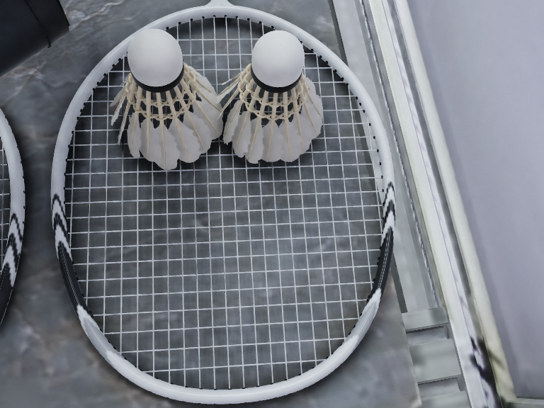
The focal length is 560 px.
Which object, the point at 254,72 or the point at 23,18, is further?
the point at 254,72

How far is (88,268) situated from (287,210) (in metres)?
0.118

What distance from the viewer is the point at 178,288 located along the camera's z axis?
319mm

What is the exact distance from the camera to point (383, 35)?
1.333 feet

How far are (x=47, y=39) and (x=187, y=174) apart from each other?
114mm

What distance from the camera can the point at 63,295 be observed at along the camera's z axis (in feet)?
1.027

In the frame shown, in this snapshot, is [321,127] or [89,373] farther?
[321,127]

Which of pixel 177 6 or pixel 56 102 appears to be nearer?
pixel 56 102

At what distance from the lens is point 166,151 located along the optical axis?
0.321 m

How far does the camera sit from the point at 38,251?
1.048 feet

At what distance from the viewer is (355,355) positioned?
316 millimetres

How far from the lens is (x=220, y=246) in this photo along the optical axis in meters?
0.328

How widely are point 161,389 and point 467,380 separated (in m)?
0.180

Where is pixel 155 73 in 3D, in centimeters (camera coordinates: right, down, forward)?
(-5.5, -6.2, 26.7)

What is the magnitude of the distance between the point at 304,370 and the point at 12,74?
0.828ft

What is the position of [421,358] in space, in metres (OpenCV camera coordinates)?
(0.087, 0.090, 0.329)

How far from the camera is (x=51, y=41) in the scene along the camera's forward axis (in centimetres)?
25.9
